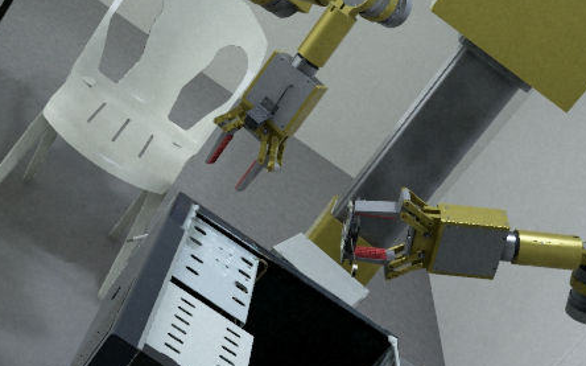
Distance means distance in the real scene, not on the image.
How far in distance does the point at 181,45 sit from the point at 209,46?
0.080 metres

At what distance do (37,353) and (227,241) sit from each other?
131.0 cm

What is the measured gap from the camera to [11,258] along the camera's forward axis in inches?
109.33

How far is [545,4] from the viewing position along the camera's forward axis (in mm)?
1799

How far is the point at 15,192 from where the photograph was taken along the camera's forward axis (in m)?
3.083

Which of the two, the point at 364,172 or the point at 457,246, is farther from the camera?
the point at 364,172

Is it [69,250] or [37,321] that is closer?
[37,321]

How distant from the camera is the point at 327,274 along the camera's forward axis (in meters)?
1.696

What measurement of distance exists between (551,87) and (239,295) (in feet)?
2.723

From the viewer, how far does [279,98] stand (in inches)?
62.83

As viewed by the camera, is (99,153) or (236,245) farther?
(99,153)

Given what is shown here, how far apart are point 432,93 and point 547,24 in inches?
8.94

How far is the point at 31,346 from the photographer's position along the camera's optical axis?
8.241 ft

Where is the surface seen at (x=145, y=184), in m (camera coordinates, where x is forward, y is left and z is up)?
(2.640, 0.366, -0.003)

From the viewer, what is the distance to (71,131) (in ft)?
8.523

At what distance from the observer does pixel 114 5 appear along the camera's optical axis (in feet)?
9.626

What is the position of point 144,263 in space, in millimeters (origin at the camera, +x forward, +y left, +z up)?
(1145, 160, -87)
